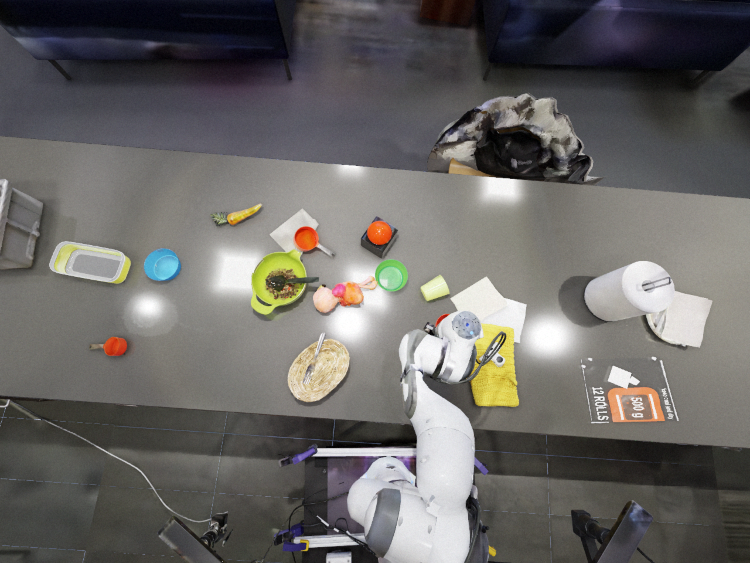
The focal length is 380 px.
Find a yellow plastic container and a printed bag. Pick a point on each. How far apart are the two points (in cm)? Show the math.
Yellow plastic container: pixel (112, 267), depth ≈ 136.7 cm
Printed bag: pixel (652, 398), depth ≈ 132.1 cm
Gap across the image ≈ 197.6 cm
Depth gap = 136.7 − 132.1 = 4.6 cm
Distance = √(gap across the image² + depth gap²) = √(197.6² + 4.6²) = 197.7 cm
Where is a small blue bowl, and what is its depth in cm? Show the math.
Position in the image: (162, 264)
Edge pixels: (144, 264), (180, 264)
Size in the image = 180 − 144 = 36 px
True size ≈ 12.4 cm
Depth = focal length × true size ÷ size in the image = 380 × 12.4 ÷ 36 = 130.9 cm
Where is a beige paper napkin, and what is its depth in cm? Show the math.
Position in the image: (479, 297)
Edge pixels: (469, 286), (487, 315)
Size in the image = √((487 − 469)² + (315 − 286)²) = 34 px
True size ≈ 12.3 cm
Depth = focal length × true size ÷ size in the image = 380 × 12.3 ÷ 34 = 137.5 cm
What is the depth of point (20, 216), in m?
1.317
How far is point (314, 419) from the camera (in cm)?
212.7
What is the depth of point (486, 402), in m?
1.283
